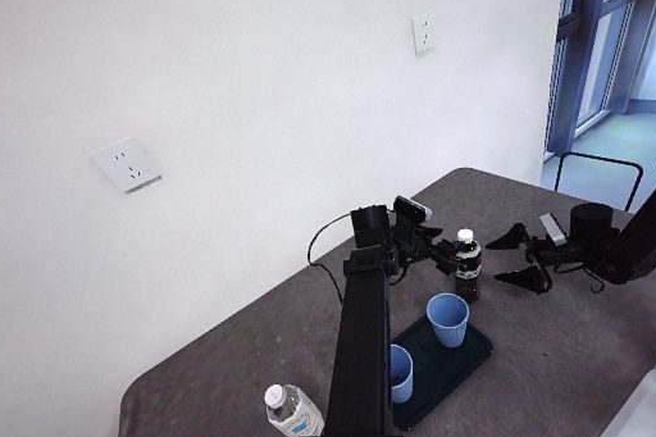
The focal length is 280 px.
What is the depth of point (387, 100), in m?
0.867
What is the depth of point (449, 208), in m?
0.985
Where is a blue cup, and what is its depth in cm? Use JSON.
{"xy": [451, 313], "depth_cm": 62.8}
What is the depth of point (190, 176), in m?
0.666
